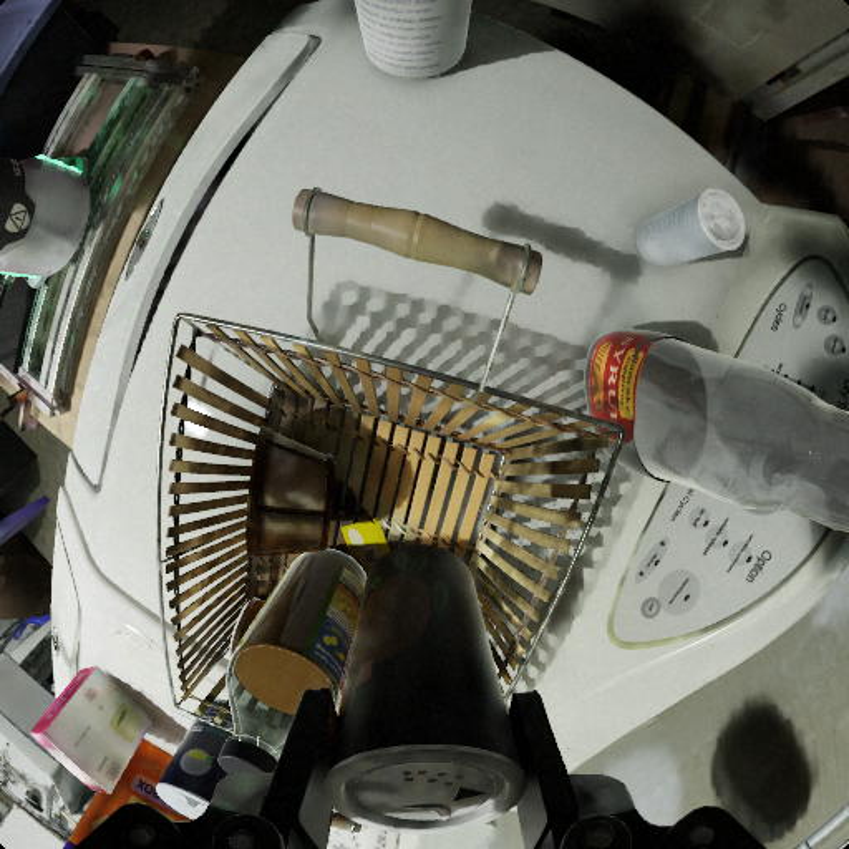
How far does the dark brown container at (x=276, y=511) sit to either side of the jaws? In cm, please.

8.8cm to the left

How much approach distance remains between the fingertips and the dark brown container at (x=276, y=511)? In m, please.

0.144m

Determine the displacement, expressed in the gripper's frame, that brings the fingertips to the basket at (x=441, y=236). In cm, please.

0.7cm to the right / 13.2cm up / 9.3cm forward

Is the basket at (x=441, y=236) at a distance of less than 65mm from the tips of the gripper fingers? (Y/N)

N

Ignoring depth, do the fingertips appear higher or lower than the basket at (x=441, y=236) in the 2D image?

lower

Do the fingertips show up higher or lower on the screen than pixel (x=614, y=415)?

lower

